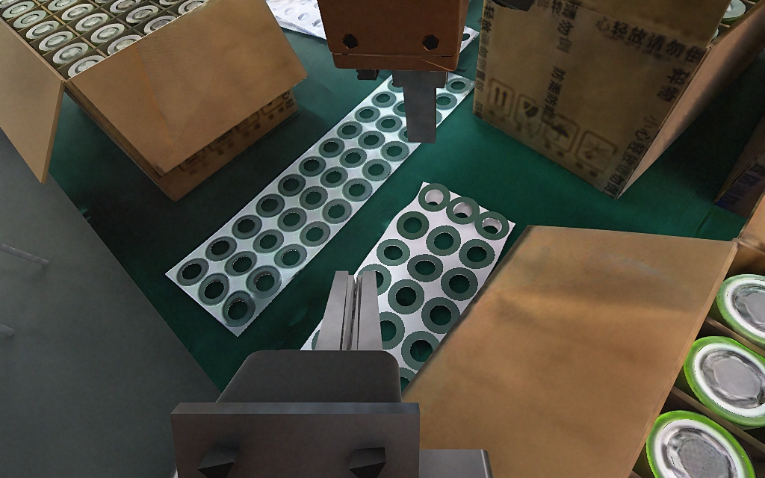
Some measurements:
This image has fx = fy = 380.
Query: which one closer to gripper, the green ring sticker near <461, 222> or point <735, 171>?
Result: The green ring sticker near <461, 222>
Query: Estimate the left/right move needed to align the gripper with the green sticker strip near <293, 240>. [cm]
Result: 8.0 centimetres left
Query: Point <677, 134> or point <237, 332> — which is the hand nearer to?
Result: Point <237, 332>
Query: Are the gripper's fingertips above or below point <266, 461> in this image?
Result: Above
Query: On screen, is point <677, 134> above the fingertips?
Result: Yes
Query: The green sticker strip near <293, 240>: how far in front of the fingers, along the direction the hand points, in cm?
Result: 21.1 centimetres
